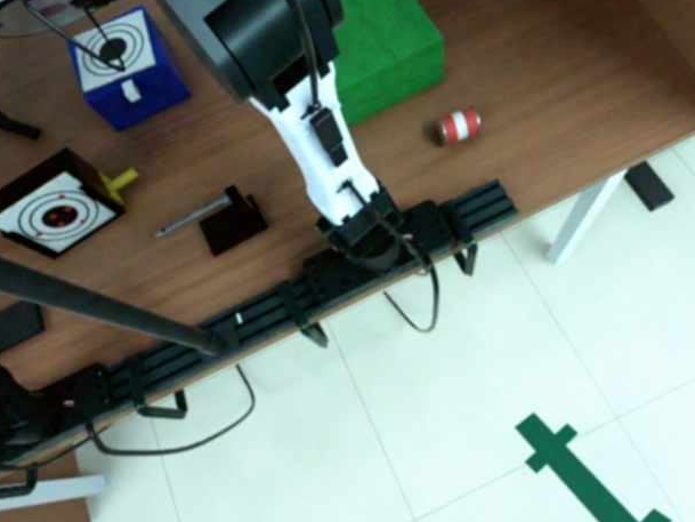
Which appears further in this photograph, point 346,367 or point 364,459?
point 346,367

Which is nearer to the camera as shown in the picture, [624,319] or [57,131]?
[57,131]

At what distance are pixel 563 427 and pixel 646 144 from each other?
2.831 ft

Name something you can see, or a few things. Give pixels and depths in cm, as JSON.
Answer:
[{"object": "can", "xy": [461, 121], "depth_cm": 70.4}, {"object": "black box", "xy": [17, 193], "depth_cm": 73.4}, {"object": "stand", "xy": [228, 230], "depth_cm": 75.1}, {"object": "blue box", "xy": [156, 86], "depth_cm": 81.8}]

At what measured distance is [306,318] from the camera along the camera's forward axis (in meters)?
0.683

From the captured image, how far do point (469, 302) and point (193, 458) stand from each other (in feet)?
3.029

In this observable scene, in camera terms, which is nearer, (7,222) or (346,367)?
(7,222)

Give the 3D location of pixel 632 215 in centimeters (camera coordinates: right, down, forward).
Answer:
(86.0, -13.7, 142.7)

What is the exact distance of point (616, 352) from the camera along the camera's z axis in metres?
1.308

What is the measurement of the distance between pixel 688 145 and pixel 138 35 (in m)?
1.541

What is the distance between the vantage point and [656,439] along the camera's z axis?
1.220 meters

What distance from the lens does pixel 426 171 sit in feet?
2.400

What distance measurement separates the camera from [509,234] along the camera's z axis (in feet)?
4.856

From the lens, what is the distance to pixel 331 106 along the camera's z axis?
0.391 meters

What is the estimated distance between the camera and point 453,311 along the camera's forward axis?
1434 mm

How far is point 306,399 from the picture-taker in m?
1.430

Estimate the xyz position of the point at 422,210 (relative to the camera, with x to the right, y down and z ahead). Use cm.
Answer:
(10.3, -6.8, 66.1)

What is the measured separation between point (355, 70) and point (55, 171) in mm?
458
